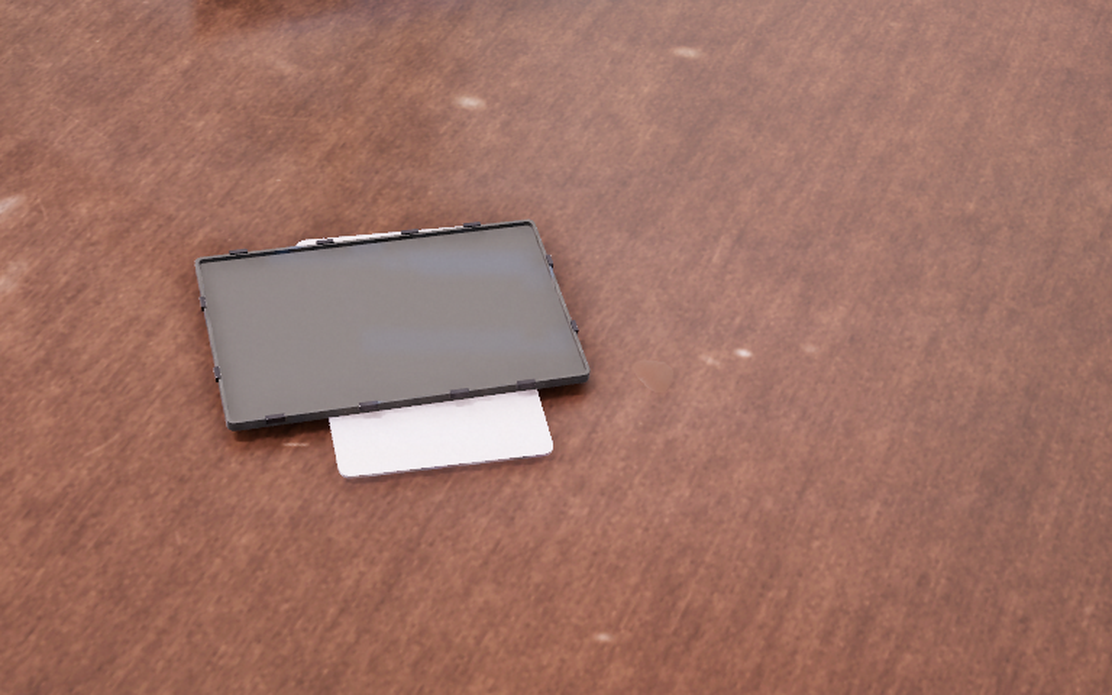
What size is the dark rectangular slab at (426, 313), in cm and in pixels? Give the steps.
Actual span ≈ 9.7 cm
Endpoints: (210, 344), (561, 295)
Span in the image = sqrt((561 - 210)^2 + (344 - 295)^2) = 354 px
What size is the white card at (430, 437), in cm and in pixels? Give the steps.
Actual span ≈ 5.5 cm
Endpoints: (334, 451), (545, 421)
Span in the image = sqrt((545 - 334)^2 + (451 - 421)^2) = 213 px
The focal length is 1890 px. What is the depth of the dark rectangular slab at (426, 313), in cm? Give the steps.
Depth = focal length * actual span / span in the image = 1890 * 9.7 / 354 = 51.8 cm
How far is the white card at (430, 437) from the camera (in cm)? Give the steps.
Depth = focal length * actual span / span in the image = 1890 * 5.5 / 213 = 48.8 cm
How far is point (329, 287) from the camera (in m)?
0.516
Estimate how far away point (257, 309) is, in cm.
50.8
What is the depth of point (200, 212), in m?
0.538
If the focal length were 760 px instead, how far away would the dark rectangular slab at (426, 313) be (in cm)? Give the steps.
Depth = focal length * actual span / span in the image = 760 * 9.7 / 354 = 20.8 cm
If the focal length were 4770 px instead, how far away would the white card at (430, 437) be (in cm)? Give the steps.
Depth = focal length * actual span / span in the image = 4770 * 5.5 / 213 = 123.2 cm
